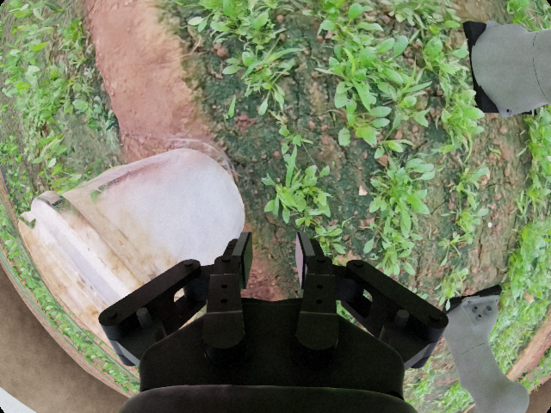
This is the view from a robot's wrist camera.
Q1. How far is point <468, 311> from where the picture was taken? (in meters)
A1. 0.443m.

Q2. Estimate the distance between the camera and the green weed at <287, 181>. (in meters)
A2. 0.349m.

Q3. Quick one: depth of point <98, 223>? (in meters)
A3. 0.167m.

